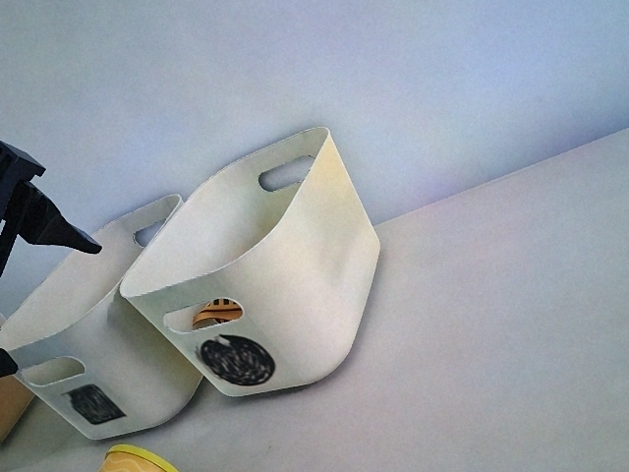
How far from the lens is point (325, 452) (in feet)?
1.405

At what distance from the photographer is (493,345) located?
1.408ft

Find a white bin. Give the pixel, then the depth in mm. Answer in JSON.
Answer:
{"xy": [302, 298], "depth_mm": 459}

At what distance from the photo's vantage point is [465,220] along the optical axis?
58.9cm

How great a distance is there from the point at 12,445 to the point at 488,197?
629 millimetres

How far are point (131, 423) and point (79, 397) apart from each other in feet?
0.181

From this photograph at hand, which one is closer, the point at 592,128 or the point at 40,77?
the point at 592,128

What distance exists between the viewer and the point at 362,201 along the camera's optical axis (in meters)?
0.669

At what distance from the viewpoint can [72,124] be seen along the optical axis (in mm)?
675

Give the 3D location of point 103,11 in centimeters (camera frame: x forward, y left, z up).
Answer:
(59.7, 21.8, 23.2)

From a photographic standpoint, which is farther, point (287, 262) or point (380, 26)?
point (380, 26)

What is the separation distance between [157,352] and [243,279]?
16.5cm

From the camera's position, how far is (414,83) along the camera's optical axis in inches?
23.09

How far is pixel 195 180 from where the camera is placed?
2.262ft

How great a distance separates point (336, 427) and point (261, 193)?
0.309m

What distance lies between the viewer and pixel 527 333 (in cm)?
42.2

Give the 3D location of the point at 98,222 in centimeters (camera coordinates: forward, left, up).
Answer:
(74.7, 27.9, 1.7)

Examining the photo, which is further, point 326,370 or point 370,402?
point 326,370
